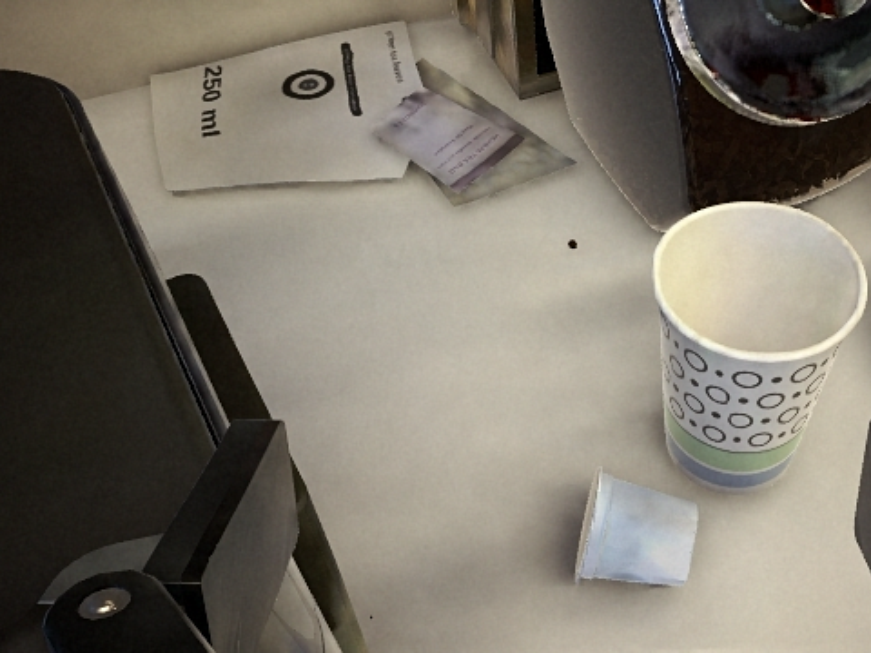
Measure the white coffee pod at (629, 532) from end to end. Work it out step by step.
Actual span ≈ 4.6 cm
Edge pixels: (582, 524), (693, 544)
Apparent span = √((693 - 582)² + (544 - 524)²) = 113 px
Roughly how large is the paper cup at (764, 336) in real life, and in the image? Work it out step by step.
Actual span ≈ 12.8 cm
Edge pixels: (752, 201), (777, 480)
Apparent span = √((777 - 752)² + (480 - 201)²) = 280 px
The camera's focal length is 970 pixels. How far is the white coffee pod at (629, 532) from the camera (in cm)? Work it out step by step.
Depth = focal length · actual span / apparent span = 970 · 4.6 / 113 = 39.5 cm
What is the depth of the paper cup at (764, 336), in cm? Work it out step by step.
Depth = focal length · actual span / apparent span = 970 · 12.8 / 280 = 44.3 cm
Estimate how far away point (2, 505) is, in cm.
20.4
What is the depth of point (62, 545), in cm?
19.8
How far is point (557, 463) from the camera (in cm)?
46.3
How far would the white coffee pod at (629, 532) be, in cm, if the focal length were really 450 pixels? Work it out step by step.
Depth = focal length · actual span / apparent span = 450 · 4.6 / 113 = 18.3 cm
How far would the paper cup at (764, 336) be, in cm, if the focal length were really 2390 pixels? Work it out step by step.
Depth = focal length · actual span / apparent span = 2390 · 12.8 / 280 = 109.3 cm
